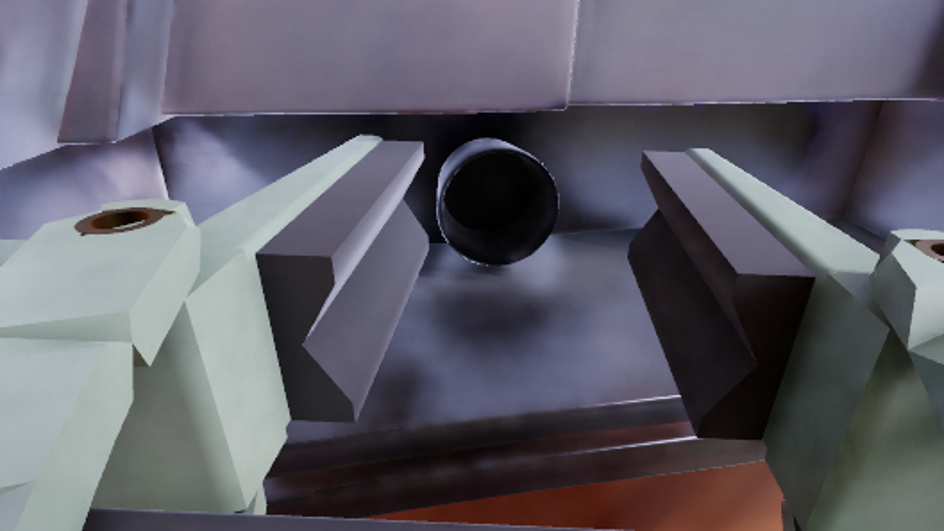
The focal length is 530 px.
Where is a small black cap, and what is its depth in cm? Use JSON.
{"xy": [497, 208], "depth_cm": 13.9}
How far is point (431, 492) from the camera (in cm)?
8.4
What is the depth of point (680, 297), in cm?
7.6
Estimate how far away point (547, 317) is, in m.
0.112
